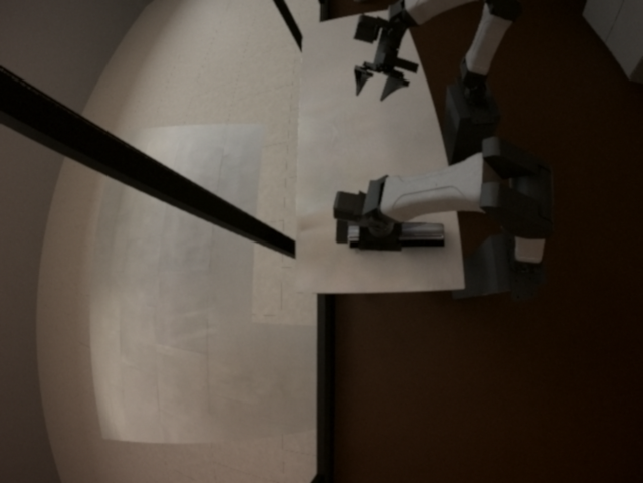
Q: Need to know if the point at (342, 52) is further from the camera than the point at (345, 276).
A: Yes.
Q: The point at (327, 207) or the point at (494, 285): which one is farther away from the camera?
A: The point at (327, 207).
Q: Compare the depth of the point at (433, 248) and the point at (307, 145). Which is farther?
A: The point at (307, 145).
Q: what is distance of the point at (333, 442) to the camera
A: 132.1 cm.
